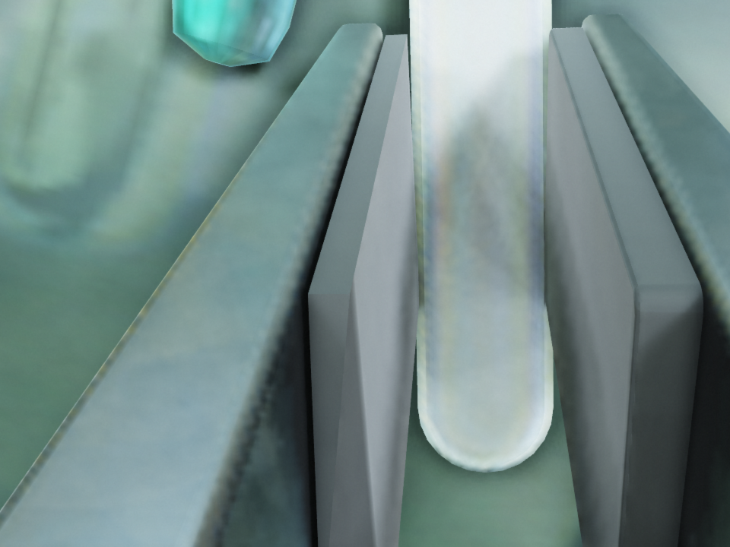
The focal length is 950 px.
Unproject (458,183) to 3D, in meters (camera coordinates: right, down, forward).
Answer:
(0.010, -0.009, 0.098)

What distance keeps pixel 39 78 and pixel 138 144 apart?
14 millimetres

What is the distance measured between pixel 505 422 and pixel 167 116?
5.1 cm

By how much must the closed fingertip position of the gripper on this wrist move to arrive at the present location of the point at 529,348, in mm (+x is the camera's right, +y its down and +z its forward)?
(5, 18, 4)

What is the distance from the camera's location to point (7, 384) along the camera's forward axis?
0.116 meters

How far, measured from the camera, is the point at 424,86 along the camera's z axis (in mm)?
97

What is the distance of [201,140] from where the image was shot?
0.110 metres

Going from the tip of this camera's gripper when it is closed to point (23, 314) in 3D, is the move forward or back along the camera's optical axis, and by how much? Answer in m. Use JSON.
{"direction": "forward", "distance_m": 0.019}

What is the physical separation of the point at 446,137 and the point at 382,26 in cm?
1.7

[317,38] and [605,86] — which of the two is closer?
[605,86]

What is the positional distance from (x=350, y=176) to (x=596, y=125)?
1.7 centimetres

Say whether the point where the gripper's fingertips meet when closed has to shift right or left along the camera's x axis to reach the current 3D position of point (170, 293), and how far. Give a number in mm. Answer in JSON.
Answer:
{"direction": "left", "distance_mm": 21}

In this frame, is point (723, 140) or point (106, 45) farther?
point (106, 45)

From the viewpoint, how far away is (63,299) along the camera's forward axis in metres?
0.114

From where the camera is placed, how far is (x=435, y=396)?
10.0 centimetres

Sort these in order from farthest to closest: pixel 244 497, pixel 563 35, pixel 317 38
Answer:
pixel 317 38
pixel 563 35
pixel 244 497

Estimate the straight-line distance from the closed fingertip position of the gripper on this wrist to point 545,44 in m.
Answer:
0.014

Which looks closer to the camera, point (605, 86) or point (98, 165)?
point (605, 86)

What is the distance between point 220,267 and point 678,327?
0.022 m

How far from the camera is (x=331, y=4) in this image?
0.348 feet

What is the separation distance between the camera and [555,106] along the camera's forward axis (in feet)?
0.270

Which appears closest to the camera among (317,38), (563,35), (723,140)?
(723,140)

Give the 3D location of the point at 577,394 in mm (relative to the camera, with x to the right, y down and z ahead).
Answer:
(15, 9, 69)

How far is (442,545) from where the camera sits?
0.368ft

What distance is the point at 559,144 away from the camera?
79mm

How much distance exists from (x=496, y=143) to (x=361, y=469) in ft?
0.179

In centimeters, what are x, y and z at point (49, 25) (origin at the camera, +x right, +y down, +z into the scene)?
(-3.6, -2.8, 11.0)
